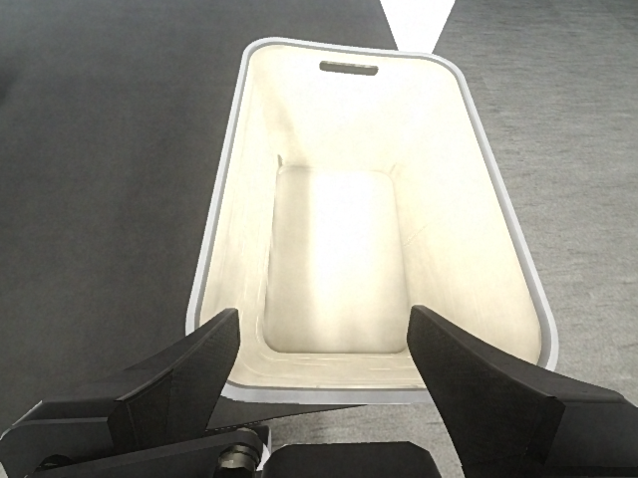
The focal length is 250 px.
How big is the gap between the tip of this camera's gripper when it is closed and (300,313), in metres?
0.244

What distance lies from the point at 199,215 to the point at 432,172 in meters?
0.357

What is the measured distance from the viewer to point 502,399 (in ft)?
0.212

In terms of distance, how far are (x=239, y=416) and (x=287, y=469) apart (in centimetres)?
35.5

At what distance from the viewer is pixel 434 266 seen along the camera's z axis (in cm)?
30.7

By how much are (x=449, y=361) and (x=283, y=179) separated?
0.401m

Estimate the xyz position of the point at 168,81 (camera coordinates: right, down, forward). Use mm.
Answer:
(-319, -336, 534)

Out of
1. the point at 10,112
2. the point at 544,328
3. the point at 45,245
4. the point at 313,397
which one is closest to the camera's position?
the point at 313,397

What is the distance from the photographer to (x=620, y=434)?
0.053 metres

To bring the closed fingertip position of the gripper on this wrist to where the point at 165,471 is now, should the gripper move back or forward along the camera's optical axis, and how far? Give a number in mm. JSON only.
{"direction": "back", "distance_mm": 79}

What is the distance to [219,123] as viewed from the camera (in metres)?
0.494

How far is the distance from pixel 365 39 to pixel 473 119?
54.1 cm

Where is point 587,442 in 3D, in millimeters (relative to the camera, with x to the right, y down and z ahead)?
(57, 43, 53)

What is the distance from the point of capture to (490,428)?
69 mm

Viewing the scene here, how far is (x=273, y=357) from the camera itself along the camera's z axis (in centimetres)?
28.7

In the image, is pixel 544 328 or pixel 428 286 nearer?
pixel 544 328

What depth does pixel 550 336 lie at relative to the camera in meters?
0.161

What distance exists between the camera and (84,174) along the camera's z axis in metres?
0.433

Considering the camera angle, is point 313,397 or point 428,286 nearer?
point 313,397

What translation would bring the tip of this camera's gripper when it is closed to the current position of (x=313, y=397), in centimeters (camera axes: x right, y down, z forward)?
(-0.5, 4.7, 1.5)

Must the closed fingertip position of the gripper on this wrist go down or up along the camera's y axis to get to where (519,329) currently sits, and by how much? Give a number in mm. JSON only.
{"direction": "down", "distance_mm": 26}

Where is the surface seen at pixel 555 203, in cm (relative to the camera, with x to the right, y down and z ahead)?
(129.9, -19.4, 137.8)

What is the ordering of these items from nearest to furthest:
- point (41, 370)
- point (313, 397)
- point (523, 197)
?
point (313, 397) < point (41, 370) < point (523, 197)

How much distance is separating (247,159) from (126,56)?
0.558 metres

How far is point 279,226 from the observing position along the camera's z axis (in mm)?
409

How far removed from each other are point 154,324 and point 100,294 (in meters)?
0.093
